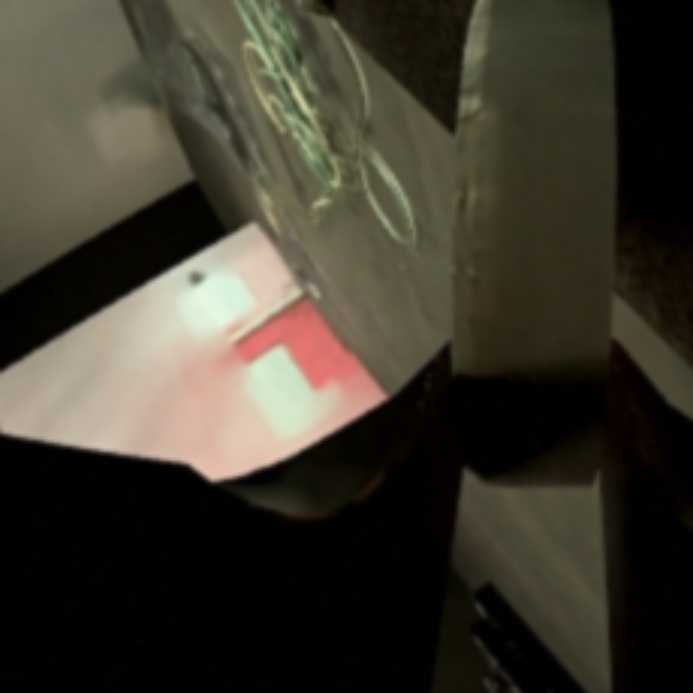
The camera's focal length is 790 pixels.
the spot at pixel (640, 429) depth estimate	9.6 cm.
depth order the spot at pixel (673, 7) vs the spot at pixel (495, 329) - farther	The spot at pixel (673, 7).
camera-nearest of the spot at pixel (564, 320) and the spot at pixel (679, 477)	The spot at pixel (679, 477).
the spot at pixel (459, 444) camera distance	13.5 cm.
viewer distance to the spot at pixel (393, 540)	9.1 cm.
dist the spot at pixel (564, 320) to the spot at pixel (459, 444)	3.4 cm.
